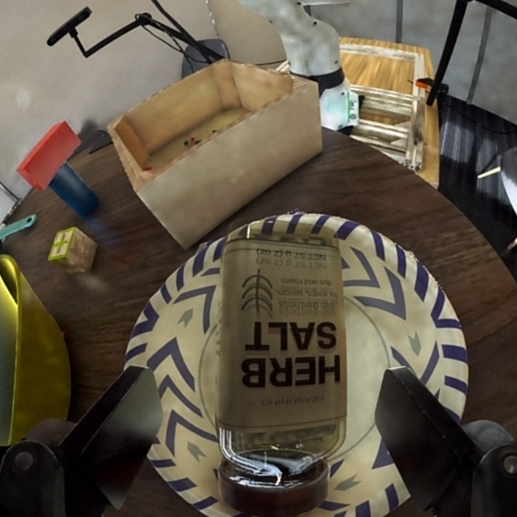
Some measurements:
The lateral move that lines the hand up with the blue block seen at (x=70, y=179) is 187mm to the left.
The point at (x=441, y=210) lies roughly 160mm from the fingertips.
When the wooden box seen at (x=277, y=140) and the red block seen at (x=48, y=158) are compared by distance to the fingertips, the closer is the wooden box.
Relative to the fingertips, the closer of the point at (x=294, y=279) and the wooden toy block seen at (x=74, y=245) is the point at (x=294, y=279).
The sideways correction needed to align the end effector with the point at (x=128, y=213) is 127mm to the left.
